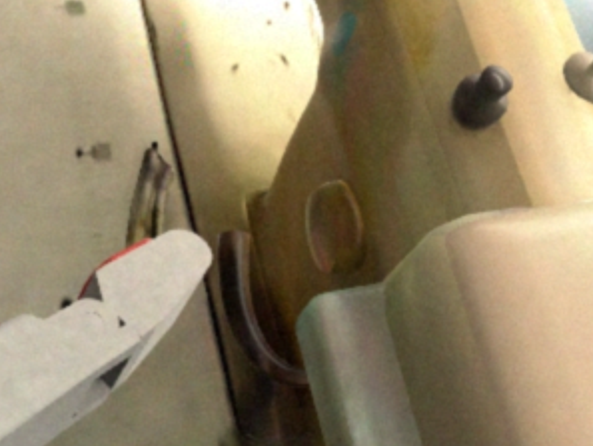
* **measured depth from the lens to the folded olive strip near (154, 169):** 51.9 centimeters
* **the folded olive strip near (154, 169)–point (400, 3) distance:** 22.5 centimeters
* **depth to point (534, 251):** 28.7 centimeters
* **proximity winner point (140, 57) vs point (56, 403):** Point (56, 403)
